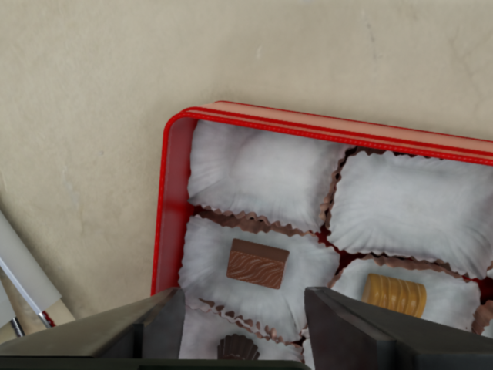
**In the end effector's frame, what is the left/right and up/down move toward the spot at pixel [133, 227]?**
left: 2.9 inches, then up: 1.5 inches

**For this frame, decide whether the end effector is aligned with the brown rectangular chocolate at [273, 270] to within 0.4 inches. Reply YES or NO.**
NO

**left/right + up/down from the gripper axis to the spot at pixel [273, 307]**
right: 0.7 inches, then down: 0.5 inches

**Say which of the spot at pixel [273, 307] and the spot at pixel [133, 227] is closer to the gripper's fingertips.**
the spot at pixel [273, 307]

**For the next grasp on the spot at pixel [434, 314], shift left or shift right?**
right

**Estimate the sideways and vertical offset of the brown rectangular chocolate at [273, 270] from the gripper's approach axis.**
right: 0.6 inches, then up: 0.5 inches

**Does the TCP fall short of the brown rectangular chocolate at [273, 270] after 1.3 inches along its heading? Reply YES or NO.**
YES

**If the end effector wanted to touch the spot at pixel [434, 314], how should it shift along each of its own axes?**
right: 4.4 inches, then down: 0.5 inches, then forward: 3.2 inches

